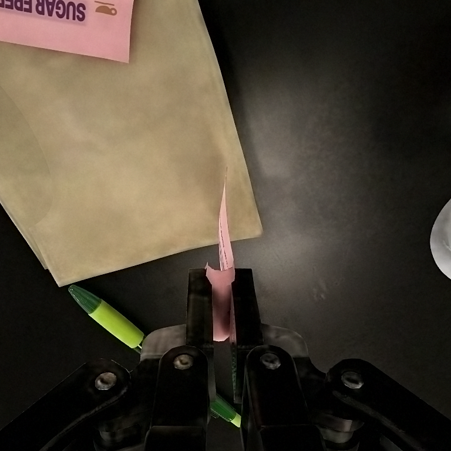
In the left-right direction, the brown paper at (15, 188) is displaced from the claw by 8.8 centimeters to the left.
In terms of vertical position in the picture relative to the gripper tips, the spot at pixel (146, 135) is further up.
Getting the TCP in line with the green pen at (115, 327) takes 5.1 centimeters to the left and 7.1 centimeters down.
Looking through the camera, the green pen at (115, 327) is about 25.0 centimeters away.
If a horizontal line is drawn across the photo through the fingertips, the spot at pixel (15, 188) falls above it.
